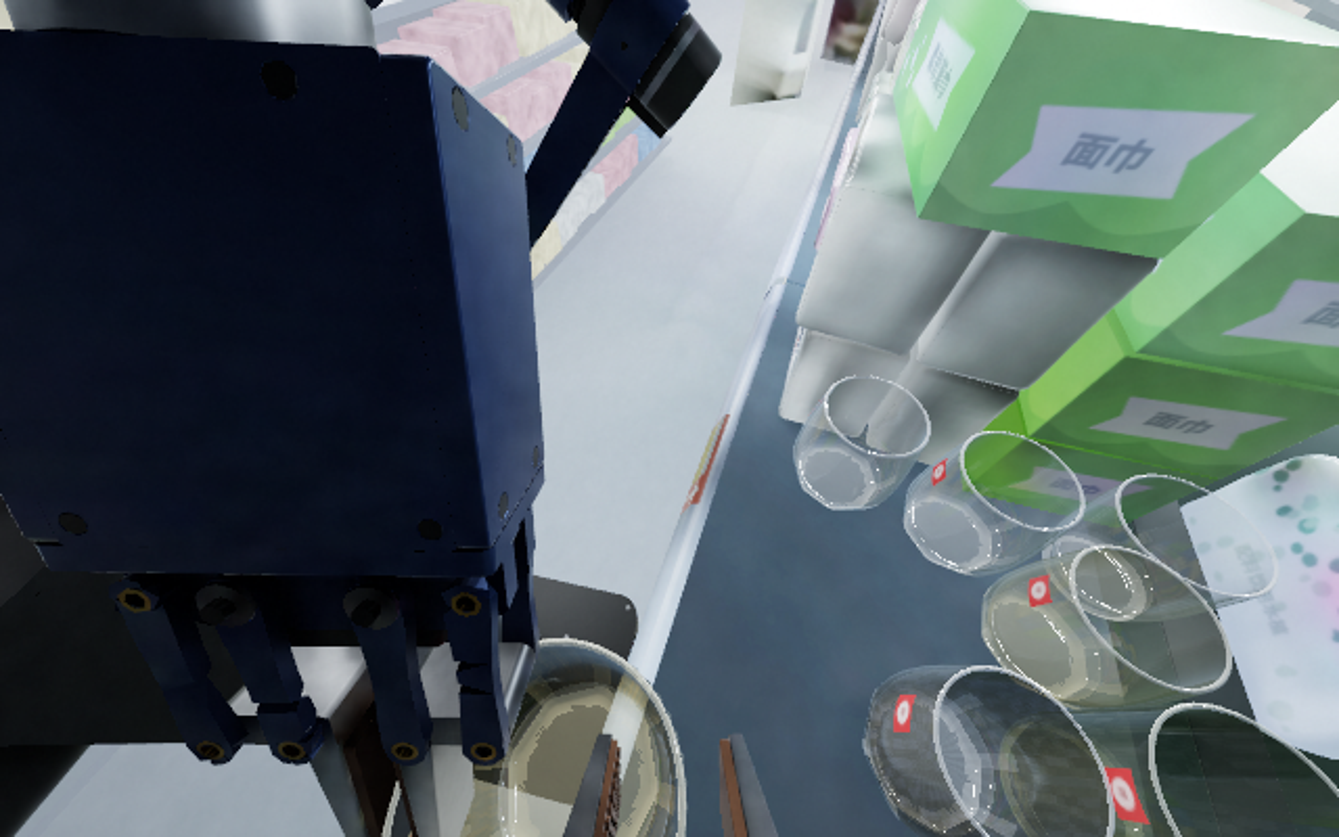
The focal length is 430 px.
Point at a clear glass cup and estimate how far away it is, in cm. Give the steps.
Pixel: (833, 461)
Endpoints: (820, 502), (898, 385)
Apparent size = sqrt((898 - 820)^2 + (502 - 385)^2) = 141 px
Physical size ≈ 10.8 cm
Depth = focal length * physical size / apparent size = 430 * 10.8 / 141 = 32.9 cm
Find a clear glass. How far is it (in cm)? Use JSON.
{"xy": [1009, 507], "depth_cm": 33.8}
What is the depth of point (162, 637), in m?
0.089
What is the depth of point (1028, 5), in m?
0.165
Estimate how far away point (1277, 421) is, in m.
0.250
